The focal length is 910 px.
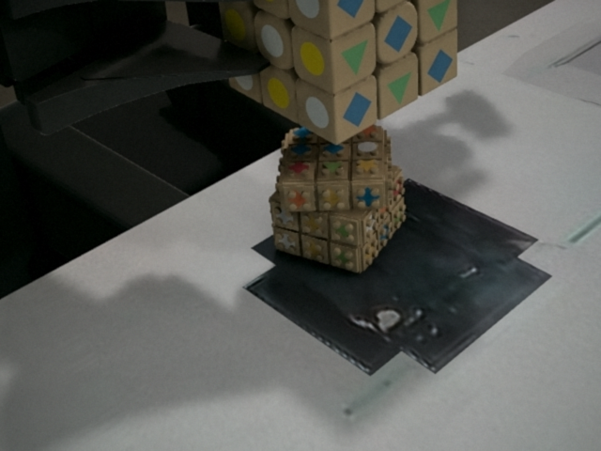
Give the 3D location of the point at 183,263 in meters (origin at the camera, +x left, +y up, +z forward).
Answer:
(0.072, -0.024, 0.562)

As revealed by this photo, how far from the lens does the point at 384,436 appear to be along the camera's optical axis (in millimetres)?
439

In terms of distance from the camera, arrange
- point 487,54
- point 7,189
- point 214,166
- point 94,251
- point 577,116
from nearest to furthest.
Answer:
point 94,251 → point 577,116 → point 487,54 → point 7,189 → point 214,166

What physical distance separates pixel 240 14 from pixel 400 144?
0.216 metres

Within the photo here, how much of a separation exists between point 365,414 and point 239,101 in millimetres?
751

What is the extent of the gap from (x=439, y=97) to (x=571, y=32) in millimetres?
157

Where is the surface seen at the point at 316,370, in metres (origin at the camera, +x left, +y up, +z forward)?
(-0.009, -0.077, 0.479)

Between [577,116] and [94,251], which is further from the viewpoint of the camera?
[577,116]

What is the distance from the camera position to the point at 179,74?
464mm

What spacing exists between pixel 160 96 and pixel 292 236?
36.10 inches

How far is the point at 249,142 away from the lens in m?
1.176

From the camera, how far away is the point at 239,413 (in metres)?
0.459

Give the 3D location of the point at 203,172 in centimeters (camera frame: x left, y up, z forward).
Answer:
(13.2, 7.2, 122.9)

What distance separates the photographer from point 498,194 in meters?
0.593

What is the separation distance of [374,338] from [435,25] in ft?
0.555

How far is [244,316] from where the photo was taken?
518mm

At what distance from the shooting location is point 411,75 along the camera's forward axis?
0.474 m

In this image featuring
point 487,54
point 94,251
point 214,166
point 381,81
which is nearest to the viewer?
point 381,81

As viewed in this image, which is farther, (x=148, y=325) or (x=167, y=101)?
(x=167, y=101)

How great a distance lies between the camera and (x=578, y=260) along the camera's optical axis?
1.748 feet

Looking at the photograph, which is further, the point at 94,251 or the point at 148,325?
the point at 94,251

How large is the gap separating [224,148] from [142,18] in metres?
0.761

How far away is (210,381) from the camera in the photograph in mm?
479
